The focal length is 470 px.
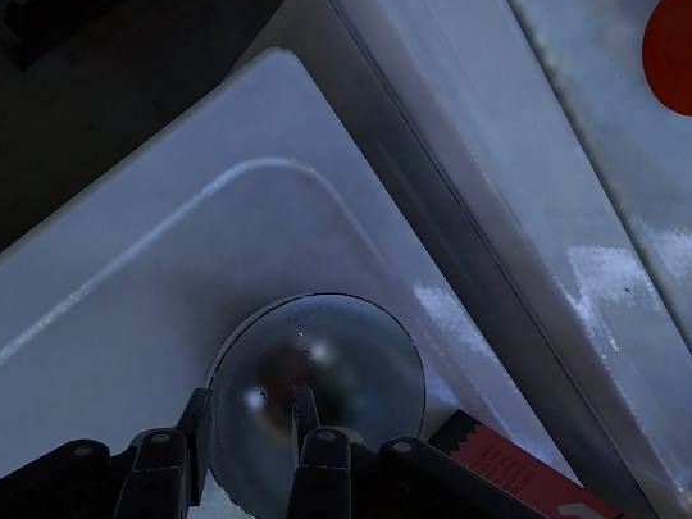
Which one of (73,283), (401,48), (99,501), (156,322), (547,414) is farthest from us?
(547,414)

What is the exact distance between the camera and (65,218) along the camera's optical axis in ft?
0.72

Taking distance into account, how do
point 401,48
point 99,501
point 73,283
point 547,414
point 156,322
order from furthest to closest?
point 547,414, point 401,48, point 156,322, point 73,283, point 99,501

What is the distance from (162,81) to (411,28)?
0.94m

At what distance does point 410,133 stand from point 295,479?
0.991ft

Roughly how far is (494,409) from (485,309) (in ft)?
0.45

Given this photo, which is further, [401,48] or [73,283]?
[401,48]

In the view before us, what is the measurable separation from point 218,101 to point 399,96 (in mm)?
142

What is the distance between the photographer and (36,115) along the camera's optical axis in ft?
3.10

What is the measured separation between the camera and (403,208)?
0.45 metres

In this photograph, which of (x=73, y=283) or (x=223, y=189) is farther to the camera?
(x=223, y=189)

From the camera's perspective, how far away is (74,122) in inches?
38.63

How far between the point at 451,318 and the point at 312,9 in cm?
23.9

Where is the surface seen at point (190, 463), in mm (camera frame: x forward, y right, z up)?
(126, -44, -57)

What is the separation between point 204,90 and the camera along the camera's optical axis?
110.6 cm

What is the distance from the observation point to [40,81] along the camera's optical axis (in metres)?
0.94

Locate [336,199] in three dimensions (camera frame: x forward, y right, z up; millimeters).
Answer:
(287, -9, 37)

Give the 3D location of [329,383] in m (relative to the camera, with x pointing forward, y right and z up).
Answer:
(0.296, -0.013, -0.077)

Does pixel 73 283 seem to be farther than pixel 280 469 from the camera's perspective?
No

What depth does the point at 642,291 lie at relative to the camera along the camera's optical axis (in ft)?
1.38

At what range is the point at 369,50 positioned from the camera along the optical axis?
0.33 metres

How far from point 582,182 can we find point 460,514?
333 mm

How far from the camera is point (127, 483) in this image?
89mm
